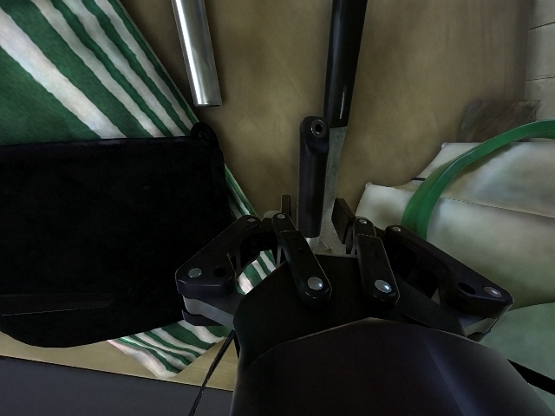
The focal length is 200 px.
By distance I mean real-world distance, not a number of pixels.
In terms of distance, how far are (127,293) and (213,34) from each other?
0.198m

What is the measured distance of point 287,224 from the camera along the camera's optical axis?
0.383 feet

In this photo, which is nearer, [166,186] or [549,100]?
[166,186]

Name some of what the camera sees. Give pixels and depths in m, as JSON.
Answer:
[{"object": "black handled potato masher", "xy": [313, 128], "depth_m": 0.180}]

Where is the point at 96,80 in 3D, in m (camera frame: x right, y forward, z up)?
(-0.099, 0.110, 0.070)

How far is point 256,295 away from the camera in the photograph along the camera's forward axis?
0.247ft

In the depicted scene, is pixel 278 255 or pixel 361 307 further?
pixel 278 255

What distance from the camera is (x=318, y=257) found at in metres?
0.097

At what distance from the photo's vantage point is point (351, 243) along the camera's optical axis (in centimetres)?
13.0

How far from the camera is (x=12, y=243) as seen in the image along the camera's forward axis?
0.386 ft

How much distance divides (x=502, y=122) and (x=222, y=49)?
42.7 centimetres

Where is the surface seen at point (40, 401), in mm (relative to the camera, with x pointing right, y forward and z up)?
(-376, 318, -308)

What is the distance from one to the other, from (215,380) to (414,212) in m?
0.321

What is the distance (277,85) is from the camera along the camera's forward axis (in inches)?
6.67

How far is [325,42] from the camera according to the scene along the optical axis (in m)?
0.173

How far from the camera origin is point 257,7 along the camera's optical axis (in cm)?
14.5

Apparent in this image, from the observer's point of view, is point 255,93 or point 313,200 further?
point 313,200

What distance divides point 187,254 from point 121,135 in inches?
3.68
